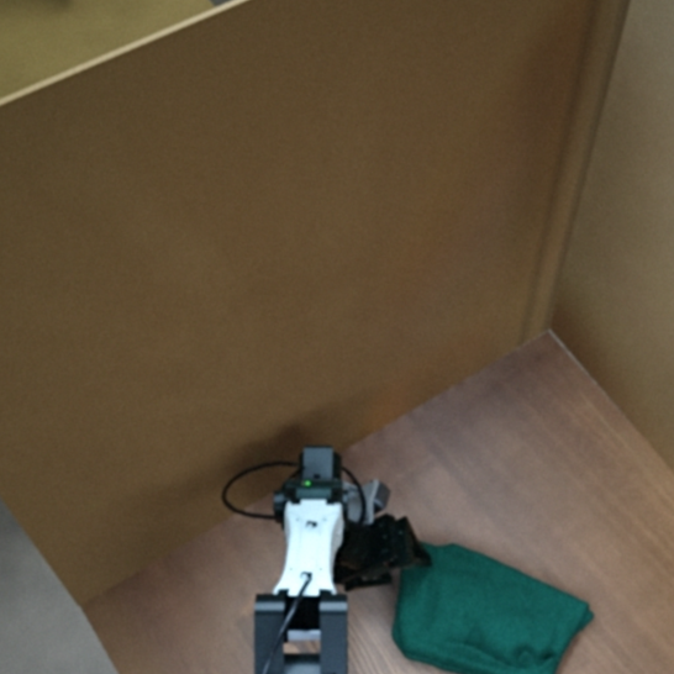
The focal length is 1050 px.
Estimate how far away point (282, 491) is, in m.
1.23
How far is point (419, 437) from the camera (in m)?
1.56
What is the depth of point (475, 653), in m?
1.35
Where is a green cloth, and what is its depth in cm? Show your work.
Pixel: (500, 607)
Edge pixels: (398, 589), (566, 648)
Size in the image = sqrt((566 - 398)^2 + (648 - 589)^2) = 178 px
Real size: about 23.4 cm
Distance from the camera = focal length * real size / size in the image = 1050 * 23.4 / 178 = 138.0 cm
